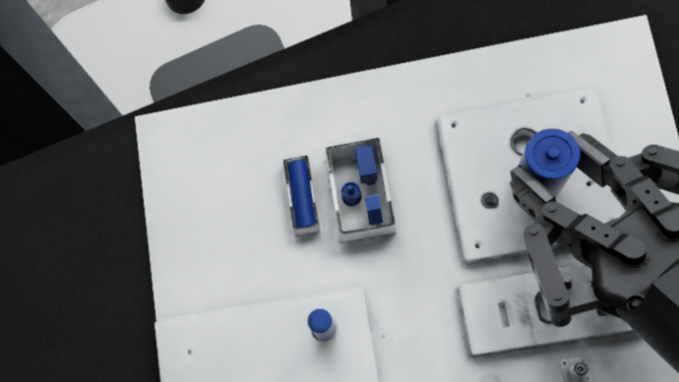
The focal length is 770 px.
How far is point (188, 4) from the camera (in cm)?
120.8
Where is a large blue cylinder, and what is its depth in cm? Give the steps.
Position in the image: (539, 157)
Edge pixels: (527, 142), (572, 172)
Size in the image = √((572 − 527)² + (172 − 142)²) = 54 px
True size ≈ 3.3 cm
Depth = focal length × true size ÷ size in the image = 770 × 3.3 ÷ 54 = 47.1 cm
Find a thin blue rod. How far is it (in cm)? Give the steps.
Position in the image: (300, 211)
Edge pixels: (296, 160), (306, 226)
Size in the image = √((306 − 296)² + (226 − 160)²) = 67 px
True size ≈ 5.0 cm
Depth = focal length × true size ÷ size in the image = 770 × 5.0 ÷ 67 = 57.5 cm
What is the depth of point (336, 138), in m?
0.570
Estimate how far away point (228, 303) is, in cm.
55.8
